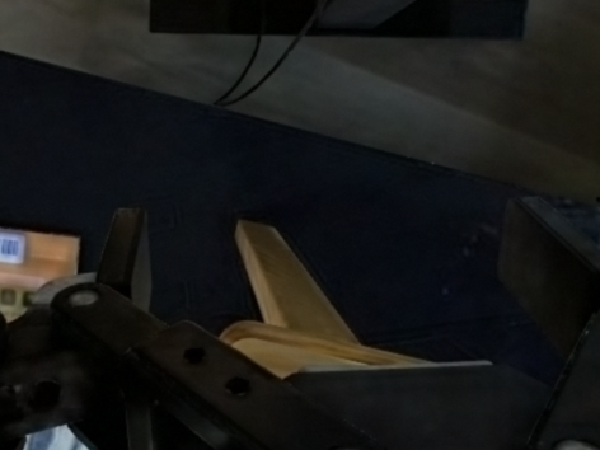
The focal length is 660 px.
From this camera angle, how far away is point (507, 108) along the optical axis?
1212 millimetres

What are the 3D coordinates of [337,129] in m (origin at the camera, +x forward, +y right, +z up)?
(1.187, 0.062, 0.172)

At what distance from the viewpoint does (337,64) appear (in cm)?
117.0

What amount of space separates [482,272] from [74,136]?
1.688 ft

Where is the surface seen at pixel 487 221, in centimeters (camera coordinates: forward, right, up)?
(82.1, 21.9, 0.5)

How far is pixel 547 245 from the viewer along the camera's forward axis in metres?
0.146

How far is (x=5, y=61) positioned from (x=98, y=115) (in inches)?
4.88

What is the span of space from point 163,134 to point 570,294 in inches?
26.55

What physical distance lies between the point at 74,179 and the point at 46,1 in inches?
19.95

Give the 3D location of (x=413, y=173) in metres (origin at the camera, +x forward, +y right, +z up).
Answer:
(0.803, 0.131, 0.062)

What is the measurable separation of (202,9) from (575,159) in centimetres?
70.7

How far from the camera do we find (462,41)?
3.891 ft

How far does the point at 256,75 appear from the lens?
115.8cm

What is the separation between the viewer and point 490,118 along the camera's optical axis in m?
1.212

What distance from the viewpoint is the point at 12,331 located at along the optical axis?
0.109 m

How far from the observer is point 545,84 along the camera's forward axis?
3.978ft

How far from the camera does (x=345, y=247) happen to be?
31.83 inches
